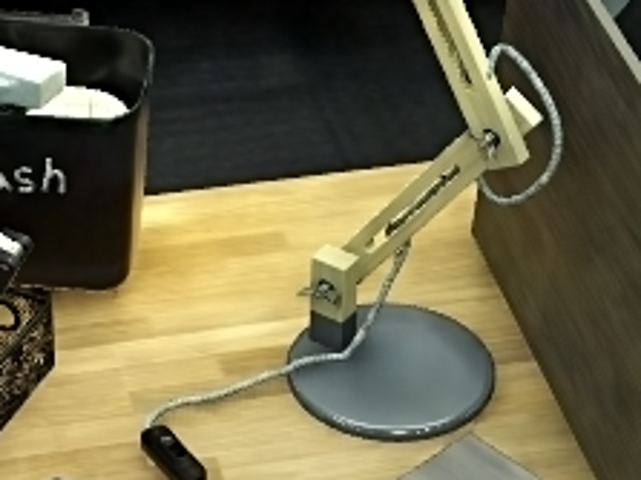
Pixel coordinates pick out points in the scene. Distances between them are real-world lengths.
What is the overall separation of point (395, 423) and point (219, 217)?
0.281 meters

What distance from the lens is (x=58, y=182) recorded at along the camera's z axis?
1.901 m

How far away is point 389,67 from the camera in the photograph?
3553mm

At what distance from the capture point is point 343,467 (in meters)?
1.827

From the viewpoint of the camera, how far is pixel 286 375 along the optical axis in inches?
74.97

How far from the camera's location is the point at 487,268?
2014mm

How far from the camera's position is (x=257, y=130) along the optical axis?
342.3 centimetres

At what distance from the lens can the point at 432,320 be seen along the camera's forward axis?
6.387 feet

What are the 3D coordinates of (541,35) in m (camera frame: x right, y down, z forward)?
(0.154, -0.142, 1.862)

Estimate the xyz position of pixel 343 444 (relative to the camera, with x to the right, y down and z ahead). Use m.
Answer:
(0.016, 0.142, 1.846)

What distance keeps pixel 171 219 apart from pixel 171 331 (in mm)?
138

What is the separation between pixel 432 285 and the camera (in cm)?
199.5

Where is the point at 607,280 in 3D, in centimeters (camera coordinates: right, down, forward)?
(19.1, 2.7, 177.5)

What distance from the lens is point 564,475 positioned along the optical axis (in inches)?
72.02
